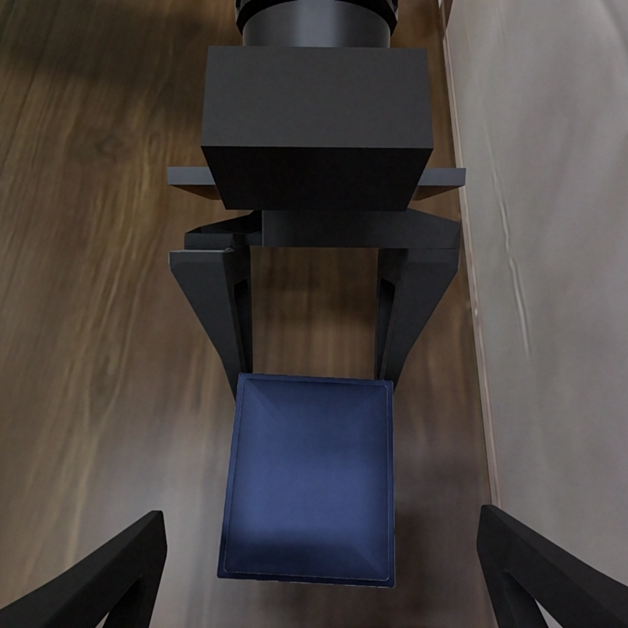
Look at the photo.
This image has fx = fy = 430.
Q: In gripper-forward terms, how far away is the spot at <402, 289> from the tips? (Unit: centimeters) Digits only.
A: 6.3
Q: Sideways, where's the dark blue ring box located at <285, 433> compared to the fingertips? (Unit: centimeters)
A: left: 1.1
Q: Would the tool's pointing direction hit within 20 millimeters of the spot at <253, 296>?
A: No.
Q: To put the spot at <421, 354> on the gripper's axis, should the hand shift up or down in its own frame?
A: down
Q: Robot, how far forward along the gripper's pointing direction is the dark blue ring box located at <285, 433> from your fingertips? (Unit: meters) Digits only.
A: 0.037
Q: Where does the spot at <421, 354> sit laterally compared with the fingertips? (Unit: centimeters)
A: right: 6.6
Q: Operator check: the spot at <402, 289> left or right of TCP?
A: right
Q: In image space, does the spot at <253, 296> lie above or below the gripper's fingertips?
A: Above.
